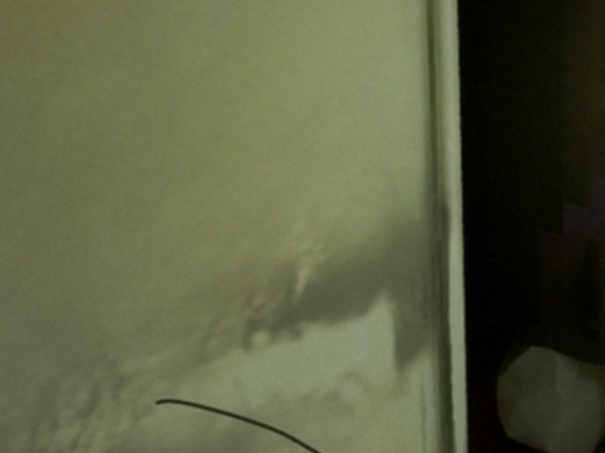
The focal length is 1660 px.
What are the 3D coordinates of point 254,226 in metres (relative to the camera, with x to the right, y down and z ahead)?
(-0.063, 0.000, 2.170)

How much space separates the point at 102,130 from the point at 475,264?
1.273 m

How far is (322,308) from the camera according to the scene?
7.639ft

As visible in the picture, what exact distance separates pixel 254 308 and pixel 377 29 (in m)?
0.418

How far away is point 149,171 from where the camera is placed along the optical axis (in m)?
1.992

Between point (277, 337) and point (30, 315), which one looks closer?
point (30, 315)

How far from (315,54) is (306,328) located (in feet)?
1.274

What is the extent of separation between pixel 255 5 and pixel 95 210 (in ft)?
1.128

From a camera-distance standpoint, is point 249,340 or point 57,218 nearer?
point 57,218

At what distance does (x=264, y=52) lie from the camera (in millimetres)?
2104

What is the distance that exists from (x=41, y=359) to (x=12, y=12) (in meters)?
0.415

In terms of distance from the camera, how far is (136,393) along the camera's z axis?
206.7cm

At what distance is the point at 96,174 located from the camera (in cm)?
192.4

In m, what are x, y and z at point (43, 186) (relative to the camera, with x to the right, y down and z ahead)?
(-0.292, -0.045, 1.864)

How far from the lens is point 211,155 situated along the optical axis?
6.796 ft

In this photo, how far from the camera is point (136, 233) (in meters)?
1.999

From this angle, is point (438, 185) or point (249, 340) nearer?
point (249, 340)

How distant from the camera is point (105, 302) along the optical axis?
78.14 inches

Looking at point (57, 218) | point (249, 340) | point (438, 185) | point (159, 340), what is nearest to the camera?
point (57, 218)

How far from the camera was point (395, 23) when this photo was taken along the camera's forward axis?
2304 millimetres

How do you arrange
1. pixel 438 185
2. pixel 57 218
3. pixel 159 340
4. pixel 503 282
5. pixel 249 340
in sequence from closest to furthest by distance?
pixel 57 218
pixel 159 340
pixel 249 340
pixel 438 185
pixel 503 282

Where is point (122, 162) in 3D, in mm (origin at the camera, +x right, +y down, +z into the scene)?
(-213, -75, 1952)

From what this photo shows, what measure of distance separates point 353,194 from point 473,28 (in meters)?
0.562
